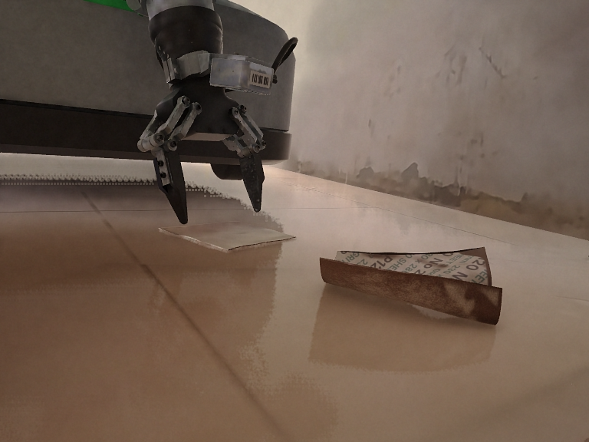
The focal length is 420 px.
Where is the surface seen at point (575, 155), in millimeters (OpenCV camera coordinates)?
(378, -88, 570)

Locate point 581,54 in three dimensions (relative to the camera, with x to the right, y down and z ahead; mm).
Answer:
(382, -222, 563)

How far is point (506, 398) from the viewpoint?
174mm

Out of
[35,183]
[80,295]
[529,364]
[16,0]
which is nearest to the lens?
[529,364]

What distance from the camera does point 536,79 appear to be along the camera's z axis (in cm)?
61.3

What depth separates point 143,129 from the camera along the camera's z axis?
50.3 centimetres

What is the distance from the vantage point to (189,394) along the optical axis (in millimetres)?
157

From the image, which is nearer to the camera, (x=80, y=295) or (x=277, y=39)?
(x=80, y=295)

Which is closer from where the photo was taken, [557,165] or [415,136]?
[557,165]

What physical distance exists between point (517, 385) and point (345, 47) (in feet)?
3.04

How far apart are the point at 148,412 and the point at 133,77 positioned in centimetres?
43.7

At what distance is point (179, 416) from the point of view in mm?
144

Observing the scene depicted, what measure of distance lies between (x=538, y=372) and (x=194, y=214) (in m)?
0.37

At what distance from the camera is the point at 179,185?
1.168 ft

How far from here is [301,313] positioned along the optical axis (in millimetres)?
238

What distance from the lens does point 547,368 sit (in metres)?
0.20

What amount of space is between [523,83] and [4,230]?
0.68 meters
